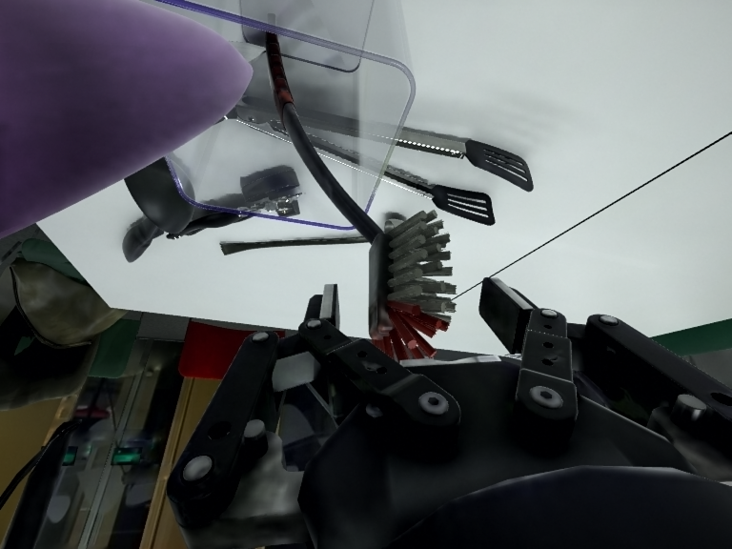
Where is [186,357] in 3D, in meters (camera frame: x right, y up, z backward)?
(-0.856, -0.397, -1.480)

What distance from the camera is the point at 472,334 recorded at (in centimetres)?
95.2

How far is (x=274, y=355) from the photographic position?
10.1 centimetres

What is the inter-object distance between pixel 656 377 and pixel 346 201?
148mm

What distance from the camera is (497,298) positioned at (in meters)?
0.144

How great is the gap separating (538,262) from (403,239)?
502 millimetres

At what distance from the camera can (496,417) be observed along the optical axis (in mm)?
75

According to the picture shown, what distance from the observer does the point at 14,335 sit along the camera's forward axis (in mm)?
1176

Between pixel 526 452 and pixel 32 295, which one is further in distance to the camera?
pixel 32 295

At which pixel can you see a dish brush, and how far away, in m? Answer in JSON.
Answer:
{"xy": [391, 252], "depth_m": 0.165}

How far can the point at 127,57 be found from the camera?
3.4cm

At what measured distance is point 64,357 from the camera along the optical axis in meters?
1.239

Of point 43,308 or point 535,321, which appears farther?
point 43,308

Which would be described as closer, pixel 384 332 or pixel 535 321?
pixel 535 321

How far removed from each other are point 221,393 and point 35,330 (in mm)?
1676

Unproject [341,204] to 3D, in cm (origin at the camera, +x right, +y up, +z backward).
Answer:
(-1.4, 4.1, -18.2)

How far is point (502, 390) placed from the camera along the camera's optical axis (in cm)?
8.4

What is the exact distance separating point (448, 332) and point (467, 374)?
885 mm
